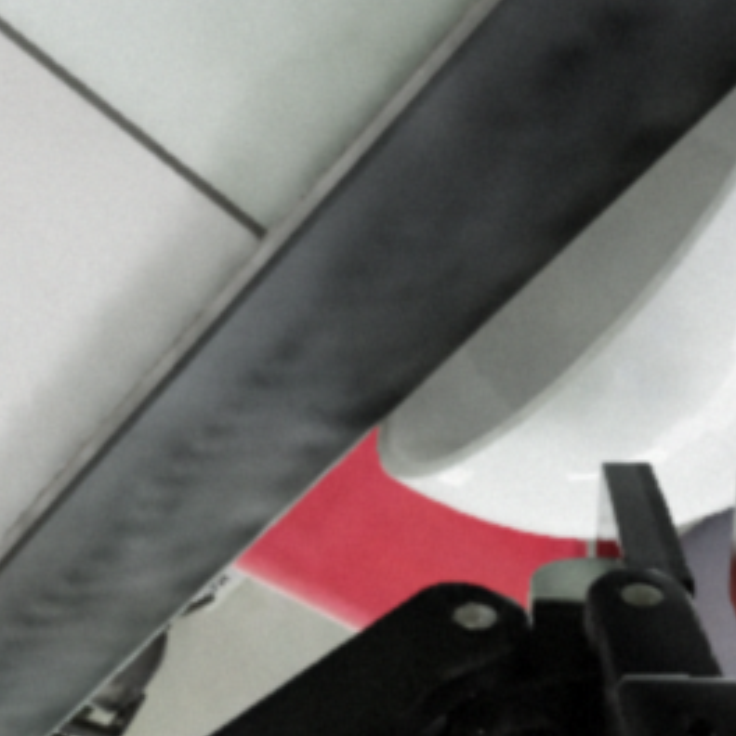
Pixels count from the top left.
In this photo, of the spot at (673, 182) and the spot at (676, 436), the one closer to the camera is the spot at (676, 436).
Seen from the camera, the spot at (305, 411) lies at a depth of 0.234 m.
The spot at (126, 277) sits 0.237 m from the camera.
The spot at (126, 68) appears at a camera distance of 0.212 m.
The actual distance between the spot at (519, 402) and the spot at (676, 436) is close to 0.087 m.
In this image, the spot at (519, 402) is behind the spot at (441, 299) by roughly 0.045 m.
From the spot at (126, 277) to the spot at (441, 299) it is 0.070 m.
